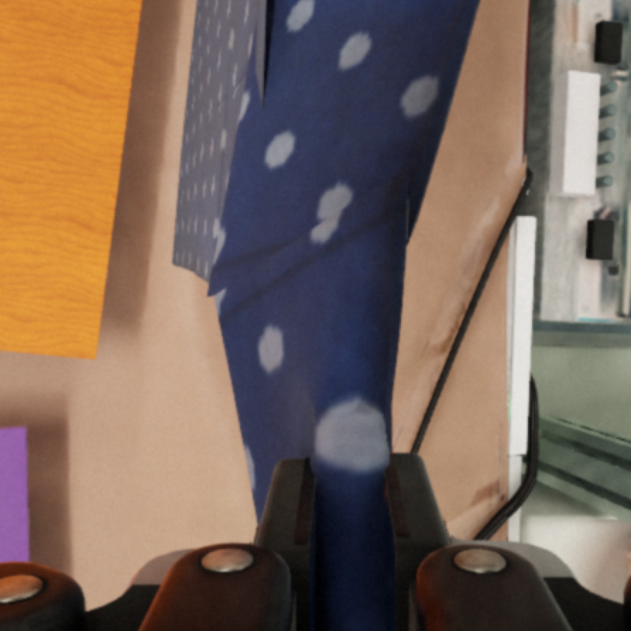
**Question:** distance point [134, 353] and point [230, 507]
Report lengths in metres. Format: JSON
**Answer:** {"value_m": 0.130}

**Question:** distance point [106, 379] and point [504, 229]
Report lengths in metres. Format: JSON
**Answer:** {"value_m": 0.311}

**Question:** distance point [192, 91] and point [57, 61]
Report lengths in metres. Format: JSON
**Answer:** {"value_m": 0.082}

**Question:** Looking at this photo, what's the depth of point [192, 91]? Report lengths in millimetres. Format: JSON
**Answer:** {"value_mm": 499}

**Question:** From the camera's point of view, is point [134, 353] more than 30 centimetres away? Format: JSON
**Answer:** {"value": true}

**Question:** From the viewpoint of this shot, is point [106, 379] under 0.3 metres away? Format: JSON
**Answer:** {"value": false}

